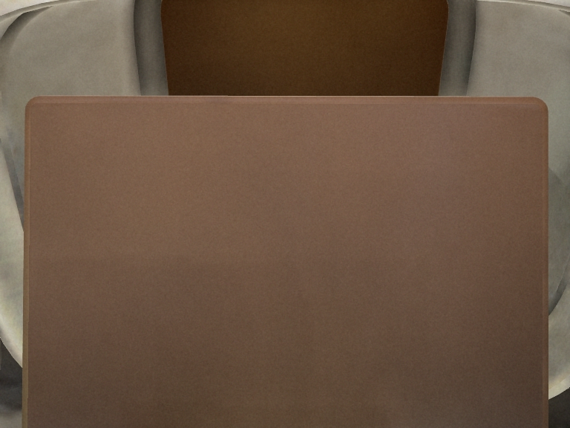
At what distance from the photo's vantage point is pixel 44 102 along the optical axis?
99 millimetres

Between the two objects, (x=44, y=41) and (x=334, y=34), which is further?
(x=334, y=34)

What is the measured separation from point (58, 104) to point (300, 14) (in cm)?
12.6

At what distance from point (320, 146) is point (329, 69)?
12.5 centimetres

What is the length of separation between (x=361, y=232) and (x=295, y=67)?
0.428 ft

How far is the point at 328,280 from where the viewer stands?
9.8 cm

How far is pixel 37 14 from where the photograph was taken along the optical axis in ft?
0.444

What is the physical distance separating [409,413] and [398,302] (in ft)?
0.056

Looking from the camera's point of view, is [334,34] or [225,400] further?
[334,34]

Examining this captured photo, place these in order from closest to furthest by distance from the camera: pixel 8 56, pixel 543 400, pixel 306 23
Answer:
pixel 543 400 < pixel 8 56 < pixel 306 23

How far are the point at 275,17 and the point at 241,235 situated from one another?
5.11 inches

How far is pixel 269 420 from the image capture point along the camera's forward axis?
0.098m

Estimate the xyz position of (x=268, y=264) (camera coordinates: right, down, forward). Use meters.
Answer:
(-0.003, 0.008, 0.098)

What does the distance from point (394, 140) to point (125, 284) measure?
4.8 centimetres

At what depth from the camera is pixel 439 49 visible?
0.696 ft

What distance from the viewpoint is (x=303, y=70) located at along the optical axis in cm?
21.7

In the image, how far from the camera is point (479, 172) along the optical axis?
9.8 centimetres

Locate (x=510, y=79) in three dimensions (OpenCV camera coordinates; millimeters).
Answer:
(70, -42, 195)

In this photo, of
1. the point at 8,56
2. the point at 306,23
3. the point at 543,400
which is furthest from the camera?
the point at 306,23

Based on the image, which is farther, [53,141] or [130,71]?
[130,71]

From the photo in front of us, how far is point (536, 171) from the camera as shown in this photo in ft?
0.321

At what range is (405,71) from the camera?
8.51 inches

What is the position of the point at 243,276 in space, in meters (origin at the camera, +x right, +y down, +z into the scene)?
(-0.007, 0.010, 0.098)
